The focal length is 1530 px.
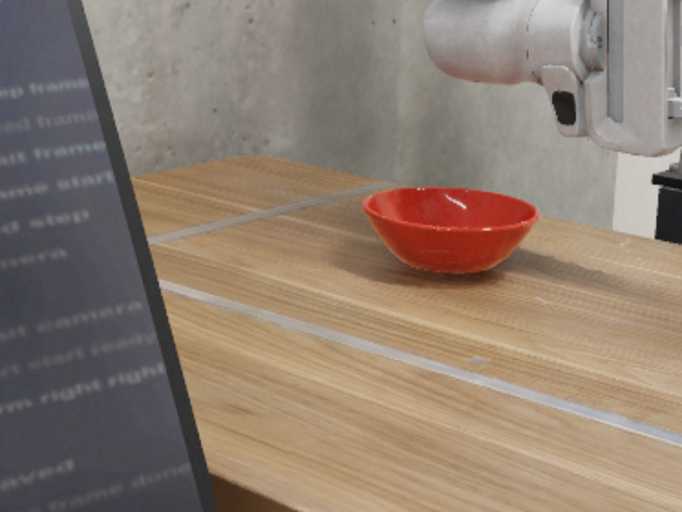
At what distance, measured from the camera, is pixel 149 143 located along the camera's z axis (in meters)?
1.77

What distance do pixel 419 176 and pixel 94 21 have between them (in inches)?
25.99

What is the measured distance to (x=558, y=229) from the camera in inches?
62.72

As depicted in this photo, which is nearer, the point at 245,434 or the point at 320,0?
the point at 245,434

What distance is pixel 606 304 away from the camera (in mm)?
1345

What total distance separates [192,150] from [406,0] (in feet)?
1.42

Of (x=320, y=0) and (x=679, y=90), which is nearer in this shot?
(x=679, y=90)

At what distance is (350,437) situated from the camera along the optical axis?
1025mm

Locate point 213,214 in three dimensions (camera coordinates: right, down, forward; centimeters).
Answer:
(-13.3, -4.3, 159.3)

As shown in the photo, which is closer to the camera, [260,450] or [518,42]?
[260,450]

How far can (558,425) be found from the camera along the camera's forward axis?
1.07 m

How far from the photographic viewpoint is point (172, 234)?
1.51 metres

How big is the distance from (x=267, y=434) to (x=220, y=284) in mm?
346

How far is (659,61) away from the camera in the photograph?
4.410 ft

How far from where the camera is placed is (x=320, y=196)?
169.3cm

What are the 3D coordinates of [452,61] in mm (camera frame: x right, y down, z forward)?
(105, -184, 1458)

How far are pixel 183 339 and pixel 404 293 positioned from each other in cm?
23.4

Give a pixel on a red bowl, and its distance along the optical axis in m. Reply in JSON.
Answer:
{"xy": [487, 222], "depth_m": 1.489}
